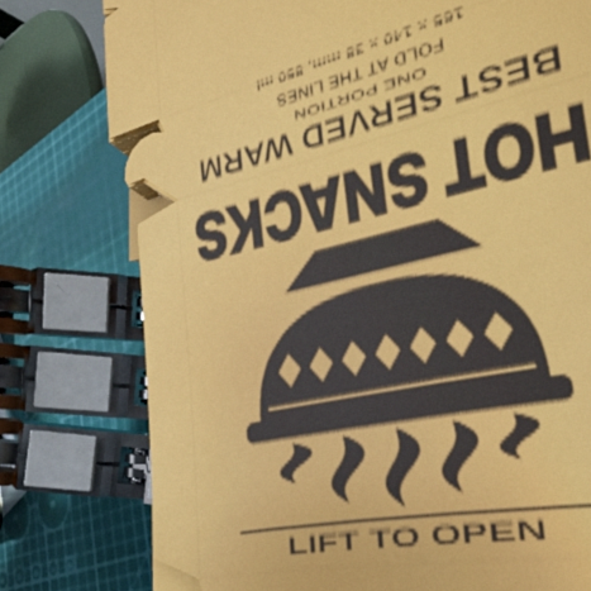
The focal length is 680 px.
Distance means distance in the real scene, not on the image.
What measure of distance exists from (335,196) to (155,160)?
8.7 cm

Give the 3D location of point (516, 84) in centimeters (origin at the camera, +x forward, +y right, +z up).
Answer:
(22.9, 7.3, 6.8)

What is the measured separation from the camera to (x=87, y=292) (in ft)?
1.12

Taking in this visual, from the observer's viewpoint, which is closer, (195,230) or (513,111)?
(513,111)

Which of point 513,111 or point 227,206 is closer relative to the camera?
point 513,111

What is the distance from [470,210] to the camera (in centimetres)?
22.6

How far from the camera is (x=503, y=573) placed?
0.19 m

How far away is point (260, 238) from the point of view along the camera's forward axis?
266 mm

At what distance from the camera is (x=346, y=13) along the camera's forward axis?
26.9cm

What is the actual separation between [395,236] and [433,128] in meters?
0.04

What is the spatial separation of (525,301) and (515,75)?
0.08 metres

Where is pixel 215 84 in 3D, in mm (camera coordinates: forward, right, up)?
(293, -29, 81)

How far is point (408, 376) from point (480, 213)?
0.06 m

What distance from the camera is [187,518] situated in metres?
0.25

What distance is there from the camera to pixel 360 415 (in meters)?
0.23

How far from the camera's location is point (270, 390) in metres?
0.25
